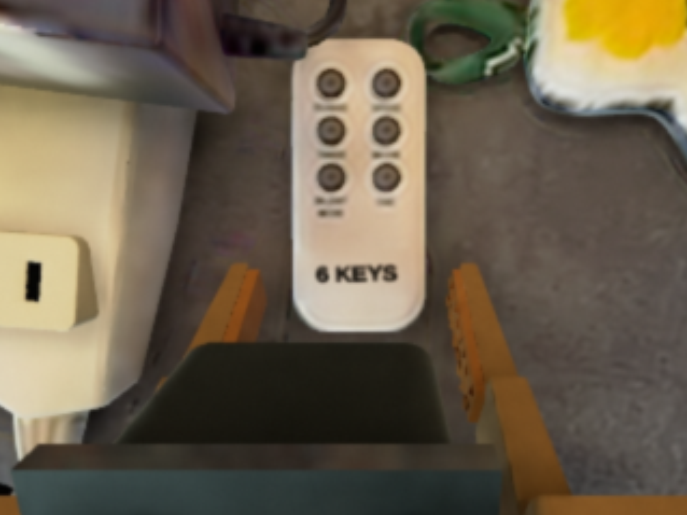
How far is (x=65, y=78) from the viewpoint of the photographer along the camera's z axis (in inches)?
3.22

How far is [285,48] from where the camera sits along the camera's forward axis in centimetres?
8.4

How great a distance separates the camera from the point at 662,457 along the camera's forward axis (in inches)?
5.14

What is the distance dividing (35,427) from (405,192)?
0.372 feet

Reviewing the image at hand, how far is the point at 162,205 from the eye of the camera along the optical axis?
12.2cm

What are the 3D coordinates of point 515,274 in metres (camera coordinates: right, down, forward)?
(0.052, 0.004, 0.128)

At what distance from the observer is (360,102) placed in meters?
0.120

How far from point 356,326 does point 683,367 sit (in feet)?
0.324

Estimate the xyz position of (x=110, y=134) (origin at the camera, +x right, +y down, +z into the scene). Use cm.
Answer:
(-5.0, -2.8, 10.0)

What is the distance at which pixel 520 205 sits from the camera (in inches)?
4.92

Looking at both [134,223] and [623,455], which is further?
[623,455]

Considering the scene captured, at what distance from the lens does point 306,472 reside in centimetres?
2.6

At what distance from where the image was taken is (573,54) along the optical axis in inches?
4.21

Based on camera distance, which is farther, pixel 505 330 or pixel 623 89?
pixel 505 330

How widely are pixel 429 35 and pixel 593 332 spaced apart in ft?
0.329

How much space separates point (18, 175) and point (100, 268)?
0.026 metres

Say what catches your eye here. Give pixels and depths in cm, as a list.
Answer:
- white remote control (369, 231): 12.4 cm
